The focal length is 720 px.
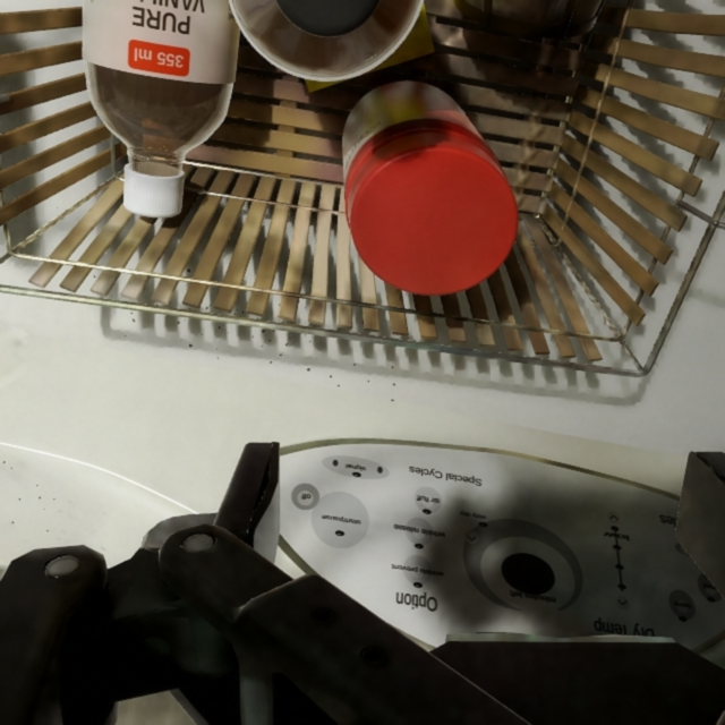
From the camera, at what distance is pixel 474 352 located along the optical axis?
13.62 inches

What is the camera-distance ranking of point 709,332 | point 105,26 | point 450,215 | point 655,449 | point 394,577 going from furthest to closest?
1. point 655,449
2. point 709,332
3. point 394,577
4. point 105,26
5. point 450,215

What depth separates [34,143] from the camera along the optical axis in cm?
38.3

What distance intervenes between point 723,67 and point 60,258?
0.306 m

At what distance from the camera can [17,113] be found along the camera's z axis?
1.231ft

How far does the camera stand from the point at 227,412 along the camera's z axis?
1.457 feet

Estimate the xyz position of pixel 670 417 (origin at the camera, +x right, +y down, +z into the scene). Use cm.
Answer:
(21.2, 3.8, 49.5)

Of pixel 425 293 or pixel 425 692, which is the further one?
pixel 425 293

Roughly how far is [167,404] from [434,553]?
184mm

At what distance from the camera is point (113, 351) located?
44.9 centimetres

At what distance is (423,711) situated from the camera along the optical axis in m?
0.072

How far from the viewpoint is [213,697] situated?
0.108 meters

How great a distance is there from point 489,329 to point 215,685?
0.272 metres

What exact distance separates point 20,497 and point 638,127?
389 mm

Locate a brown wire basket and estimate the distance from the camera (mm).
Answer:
(537, 53), 363 mm

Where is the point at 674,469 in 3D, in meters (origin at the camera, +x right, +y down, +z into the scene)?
(0.219, 0.075, 0.505)

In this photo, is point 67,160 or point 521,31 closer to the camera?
point 521,31

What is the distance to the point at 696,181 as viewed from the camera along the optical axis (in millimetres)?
317
